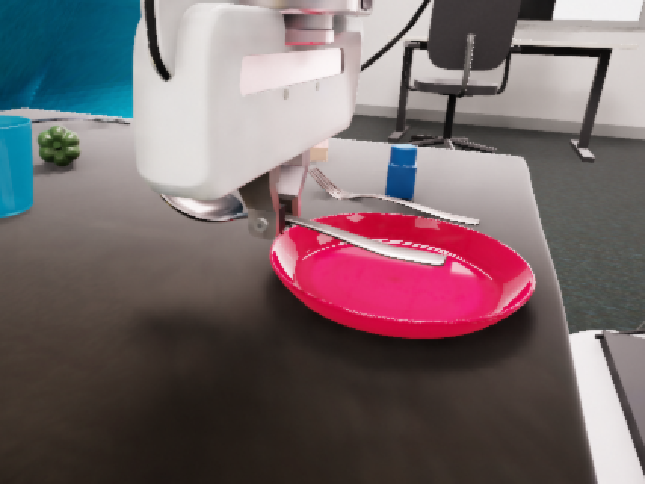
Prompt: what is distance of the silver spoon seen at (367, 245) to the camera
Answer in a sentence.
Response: Seen from the camera, the silver spoon seen at (367, 245) lies at a depth of 283 mm.

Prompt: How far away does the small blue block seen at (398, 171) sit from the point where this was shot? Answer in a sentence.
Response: The depth of the small blue block seen at (398, 171) is 565 mm.

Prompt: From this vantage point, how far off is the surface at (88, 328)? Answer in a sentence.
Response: The camera is separated from the surface at (88, 328) by 300 mm.

